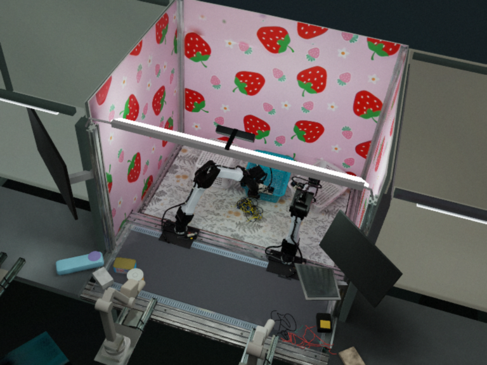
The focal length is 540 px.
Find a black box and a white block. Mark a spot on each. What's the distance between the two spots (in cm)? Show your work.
Black box: at (324, 319), depth ~ 264.4 cm
White block: at (103, 279), depth ~ 270.6 cm
Offset across the image ~ 110.6 cm
Depth offset = 270.6 - 264.4 = 6.2 cm
Distance = sqrt(offset across the image**2 + depth offset**2) = sqrt(110.6**2 + 6.2**2) = 110.8 cm
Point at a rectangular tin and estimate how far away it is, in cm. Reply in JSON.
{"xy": [123, 263], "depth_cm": 277.5}
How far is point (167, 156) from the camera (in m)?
3.489
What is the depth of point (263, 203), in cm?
321.2
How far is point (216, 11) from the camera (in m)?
2.950
